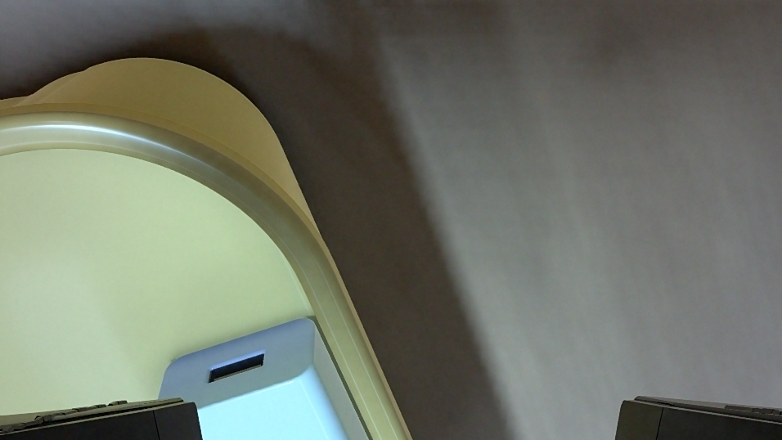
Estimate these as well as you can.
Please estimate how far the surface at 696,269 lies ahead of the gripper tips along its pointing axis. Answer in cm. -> 9.8
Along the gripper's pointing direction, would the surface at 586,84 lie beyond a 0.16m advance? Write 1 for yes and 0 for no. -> 0
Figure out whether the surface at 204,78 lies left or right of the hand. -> left
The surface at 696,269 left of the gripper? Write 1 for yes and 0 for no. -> 0
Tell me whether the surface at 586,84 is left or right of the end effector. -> right
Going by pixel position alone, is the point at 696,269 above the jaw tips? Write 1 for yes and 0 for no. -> 1
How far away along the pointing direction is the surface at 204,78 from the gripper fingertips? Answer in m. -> 0.084
